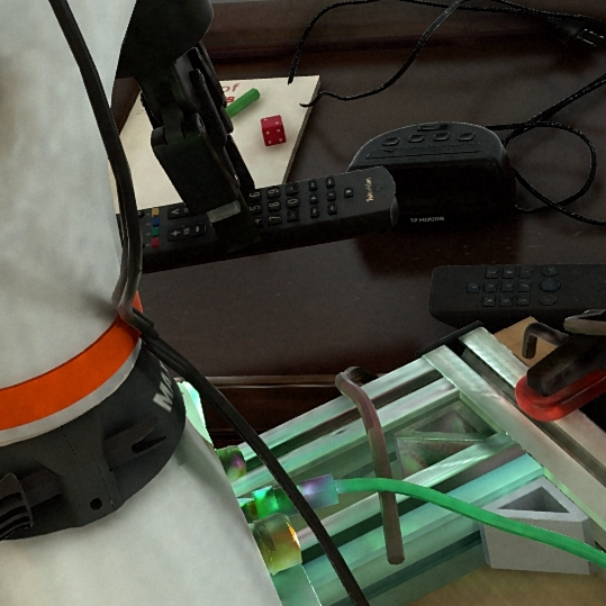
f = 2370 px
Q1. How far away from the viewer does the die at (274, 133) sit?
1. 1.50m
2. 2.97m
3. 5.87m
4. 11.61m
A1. 1.

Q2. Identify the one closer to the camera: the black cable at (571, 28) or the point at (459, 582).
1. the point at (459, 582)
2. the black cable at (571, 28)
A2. 1.

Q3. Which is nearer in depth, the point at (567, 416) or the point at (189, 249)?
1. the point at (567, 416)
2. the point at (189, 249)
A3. 1.

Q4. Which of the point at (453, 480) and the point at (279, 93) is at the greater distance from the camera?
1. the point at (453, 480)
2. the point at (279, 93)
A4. 2.

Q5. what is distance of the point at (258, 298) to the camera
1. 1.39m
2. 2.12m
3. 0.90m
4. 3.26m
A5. 1.

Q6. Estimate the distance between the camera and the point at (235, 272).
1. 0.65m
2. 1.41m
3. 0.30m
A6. 2.

